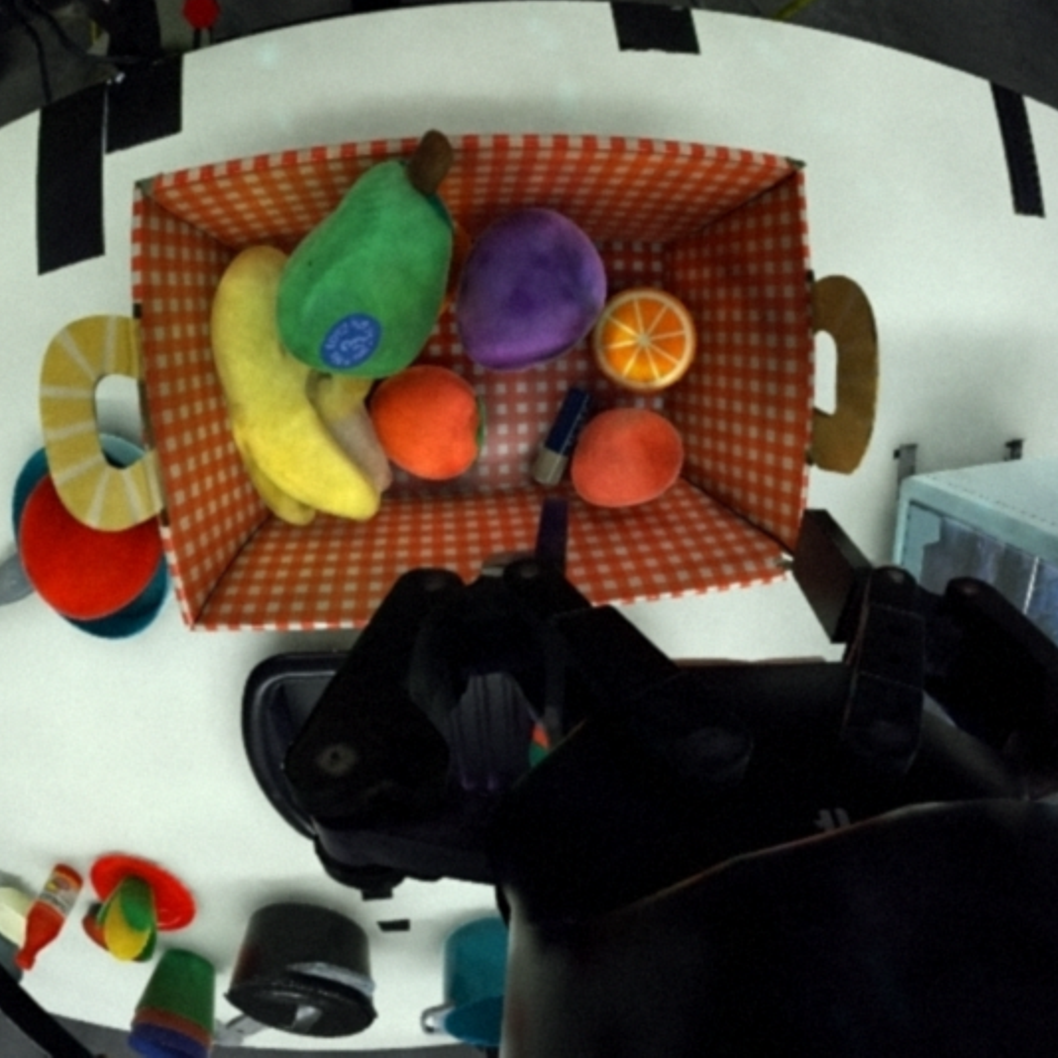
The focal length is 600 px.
Input: I'm curious how wide the plush fruit seen at 615,464 is.
Output: 49 mm wide.
